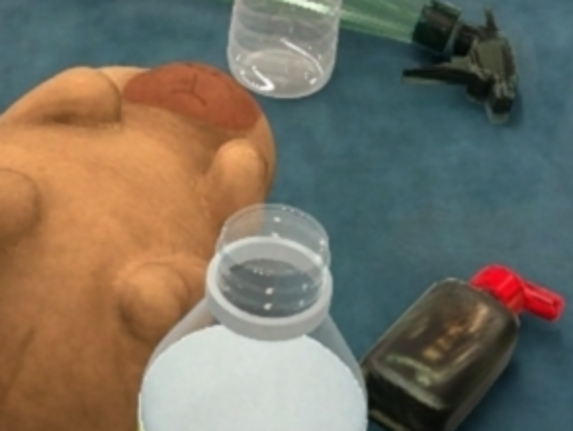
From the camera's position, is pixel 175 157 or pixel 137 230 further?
pixel 175 157

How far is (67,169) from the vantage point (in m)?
0.41

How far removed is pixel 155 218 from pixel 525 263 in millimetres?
242

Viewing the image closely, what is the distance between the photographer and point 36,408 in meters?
0.41

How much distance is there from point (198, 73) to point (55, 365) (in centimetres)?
15.8

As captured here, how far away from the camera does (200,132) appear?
0.48 meters

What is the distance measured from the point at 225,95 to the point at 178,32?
0.23 metres

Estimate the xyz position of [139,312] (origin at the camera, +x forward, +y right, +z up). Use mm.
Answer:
(390, -51, -33)

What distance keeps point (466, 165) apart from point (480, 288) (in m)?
0.13

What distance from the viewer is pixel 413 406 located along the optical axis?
18.66 inches

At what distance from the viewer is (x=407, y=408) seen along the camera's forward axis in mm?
477

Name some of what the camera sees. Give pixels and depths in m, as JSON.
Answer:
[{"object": "small dark bottle", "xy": [450, 335], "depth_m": 0.495}, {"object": "clear water bottle", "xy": [272, 38], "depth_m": 0.639}]

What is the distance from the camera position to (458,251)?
586 millimetres

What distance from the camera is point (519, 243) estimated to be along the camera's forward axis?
23.47 inches

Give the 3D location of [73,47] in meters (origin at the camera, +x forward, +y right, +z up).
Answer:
(0.686, -0.129, 0.102)

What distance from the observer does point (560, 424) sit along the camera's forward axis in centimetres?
50.8
